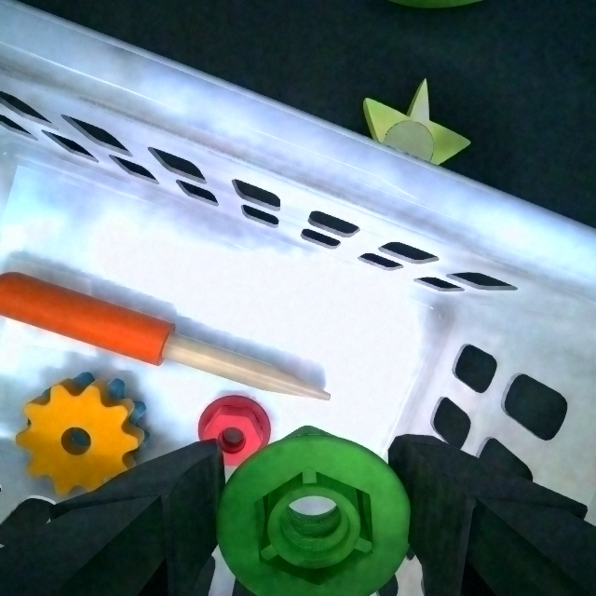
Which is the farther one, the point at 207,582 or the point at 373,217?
the point at 207,582

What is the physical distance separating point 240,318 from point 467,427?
0.412 feet

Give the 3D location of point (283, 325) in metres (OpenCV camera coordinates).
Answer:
(-0.007, 0.013, 0.211)

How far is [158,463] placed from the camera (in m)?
0.073

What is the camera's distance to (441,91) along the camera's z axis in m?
0.204

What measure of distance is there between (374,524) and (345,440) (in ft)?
0.054

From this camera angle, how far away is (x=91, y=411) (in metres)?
0.195

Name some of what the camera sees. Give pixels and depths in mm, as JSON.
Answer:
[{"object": "green ring", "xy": [252, 534], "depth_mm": 79}, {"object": "orange screwdriver", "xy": [152, 347], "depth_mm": 191}, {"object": "yellow toy", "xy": [53, 434], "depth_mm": 197}]

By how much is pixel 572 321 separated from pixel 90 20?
0.733 ft

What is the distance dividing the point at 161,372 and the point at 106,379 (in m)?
0.026

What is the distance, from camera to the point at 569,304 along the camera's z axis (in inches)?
4.80

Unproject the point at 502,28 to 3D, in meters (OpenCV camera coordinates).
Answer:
(0.091, -0.120, 0.201)

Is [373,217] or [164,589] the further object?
[373,217]

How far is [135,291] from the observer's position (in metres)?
0.208

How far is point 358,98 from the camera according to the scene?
0.669 ft

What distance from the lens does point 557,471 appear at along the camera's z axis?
13.0 cm

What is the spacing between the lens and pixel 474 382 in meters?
0.223

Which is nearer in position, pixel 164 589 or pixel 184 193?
pixel 164 589
